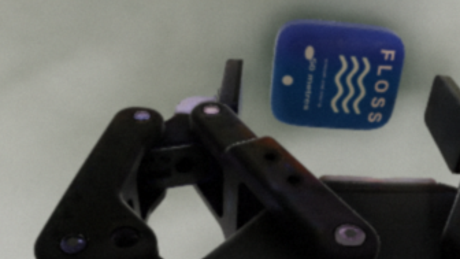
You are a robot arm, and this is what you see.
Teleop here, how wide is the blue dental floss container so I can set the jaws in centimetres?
approximately 5.1cm
